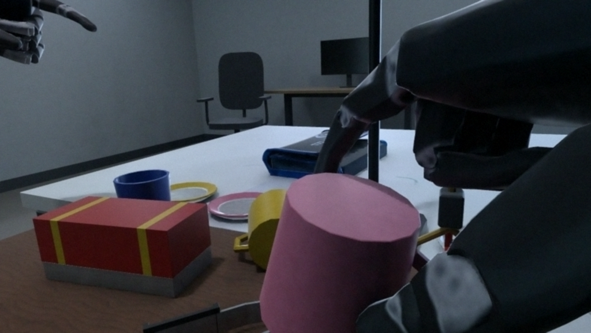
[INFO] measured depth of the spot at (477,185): 13 cm.
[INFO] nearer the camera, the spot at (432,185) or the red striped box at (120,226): The red striped box at (120,226).
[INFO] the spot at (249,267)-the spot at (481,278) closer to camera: The spot at (481,278).
